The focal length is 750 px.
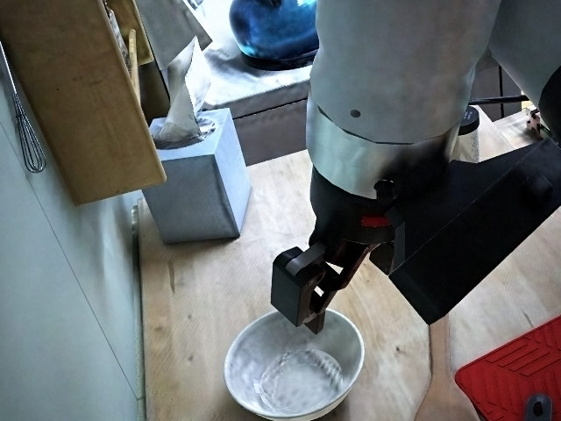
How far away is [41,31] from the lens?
671 mm

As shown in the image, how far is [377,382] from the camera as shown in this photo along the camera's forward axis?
2.500 ft

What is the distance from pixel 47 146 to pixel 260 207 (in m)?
0.371

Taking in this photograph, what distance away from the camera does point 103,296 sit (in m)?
0.799

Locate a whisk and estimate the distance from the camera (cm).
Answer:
[23,115], 64.3 cm

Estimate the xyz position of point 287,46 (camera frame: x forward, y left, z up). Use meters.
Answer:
(1.331, -0.013, 0.293)

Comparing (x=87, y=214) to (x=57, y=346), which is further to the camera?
(x=87, y=214)

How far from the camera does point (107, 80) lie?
0.709 m

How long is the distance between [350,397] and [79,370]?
0.898ft

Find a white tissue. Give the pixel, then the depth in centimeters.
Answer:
[188, 76], 97.4 centimeters

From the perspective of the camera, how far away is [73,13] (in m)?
0.667

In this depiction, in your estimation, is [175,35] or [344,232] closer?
[344,232]

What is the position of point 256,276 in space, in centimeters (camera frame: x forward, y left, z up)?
(92.9, 3.0, -8.2)

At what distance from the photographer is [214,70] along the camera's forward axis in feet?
4.593

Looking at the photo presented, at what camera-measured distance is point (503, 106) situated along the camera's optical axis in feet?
4.608

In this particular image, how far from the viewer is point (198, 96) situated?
1.004m

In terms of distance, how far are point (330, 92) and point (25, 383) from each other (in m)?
0.296

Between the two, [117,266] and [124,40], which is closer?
[117,266]

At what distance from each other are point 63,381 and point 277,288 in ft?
0.694
